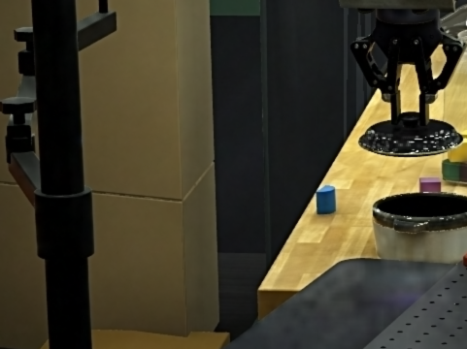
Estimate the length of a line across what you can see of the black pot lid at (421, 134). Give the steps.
Physical size: about 11.3 cm
Endpoints: (364, 134), (459, 134)
Size in the image = 459 - 364 = 95 px
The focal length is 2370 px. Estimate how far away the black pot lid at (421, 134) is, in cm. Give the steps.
Depth = focal length * physical size / size in the image = 2370 * 11.3 / 95 = 281.9 cm
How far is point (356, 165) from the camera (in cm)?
314.8
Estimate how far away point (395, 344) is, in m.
2.176
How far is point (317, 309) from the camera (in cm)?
235.0
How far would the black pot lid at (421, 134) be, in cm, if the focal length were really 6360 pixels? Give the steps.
Depth = focal length * physical size / size in the image = 6360 * 11.3 / 95 = 756.5 cm
